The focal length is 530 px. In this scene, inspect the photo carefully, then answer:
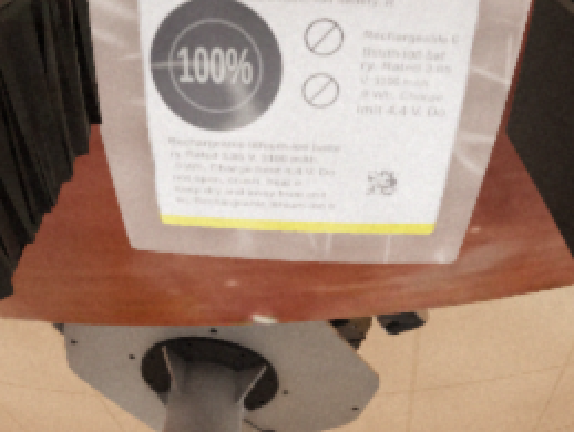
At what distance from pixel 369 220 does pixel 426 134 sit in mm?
26

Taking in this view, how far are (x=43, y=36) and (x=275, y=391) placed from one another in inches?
37.37

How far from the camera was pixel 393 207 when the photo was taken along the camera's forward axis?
12.0cm

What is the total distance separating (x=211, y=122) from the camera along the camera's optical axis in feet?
0.351

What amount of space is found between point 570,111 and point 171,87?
74mm

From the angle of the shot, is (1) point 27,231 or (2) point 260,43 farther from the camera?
(2) point 260,43

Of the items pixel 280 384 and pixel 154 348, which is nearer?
pixel 154 348

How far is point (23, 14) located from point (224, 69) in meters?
0.048

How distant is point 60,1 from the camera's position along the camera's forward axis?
65mm

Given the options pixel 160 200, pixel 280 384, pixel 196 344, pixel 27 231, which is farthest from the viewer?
pixel 280 384

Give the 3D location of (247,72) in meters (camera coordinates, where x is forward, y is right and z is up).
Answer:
(0.099, -0.008, 0.028)

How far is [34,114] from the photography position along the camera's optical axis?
0.062 m

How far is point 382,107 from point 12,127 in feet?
0.233

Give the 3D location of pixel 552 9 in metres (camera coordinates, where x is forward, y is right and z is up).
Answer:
(0.065, 0.038, 0.028)

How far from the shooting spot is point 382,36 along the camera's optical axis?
9.4 centimetres

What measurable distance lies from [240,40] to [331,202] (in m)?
0.043

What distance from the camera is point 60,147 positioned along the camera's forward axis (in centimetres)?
7.1

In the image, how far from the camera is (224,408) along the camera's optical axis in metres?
0.835

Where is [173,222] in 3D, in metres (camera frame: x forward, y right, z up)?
(0.125, -0.027, -0.002)

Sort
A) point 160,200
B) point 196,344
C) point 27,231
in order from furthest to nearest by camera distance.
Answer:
point 196,344 > point 160,200 > point 27,231

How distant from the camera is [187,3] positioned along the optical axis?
0.091 meters

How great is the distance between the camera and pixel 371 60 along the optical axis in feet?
0.319

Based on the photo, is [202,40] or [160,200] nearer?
[202,40]
